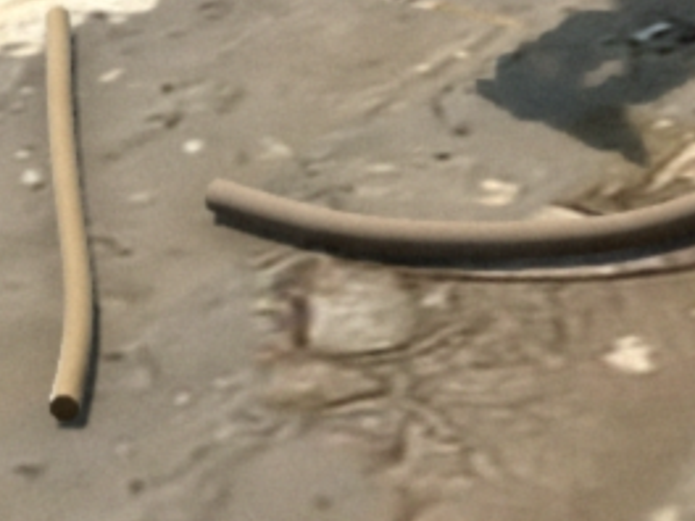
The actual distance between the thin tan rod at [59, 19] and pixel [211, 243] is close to 114 millimeters.
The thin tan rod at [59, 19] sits 856 millimeters from the camera.
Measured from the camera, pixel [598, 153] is 792 millimeters away.
